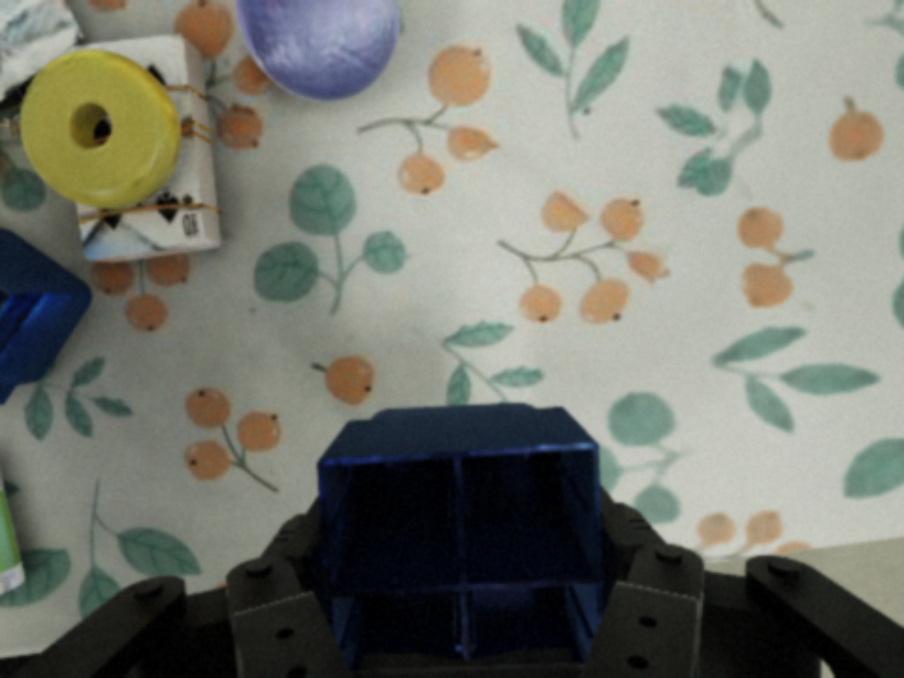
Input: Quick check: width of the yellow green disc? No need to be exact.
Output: 6 centimetres
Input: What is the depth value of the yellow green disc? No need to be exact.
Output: 22 centimetres
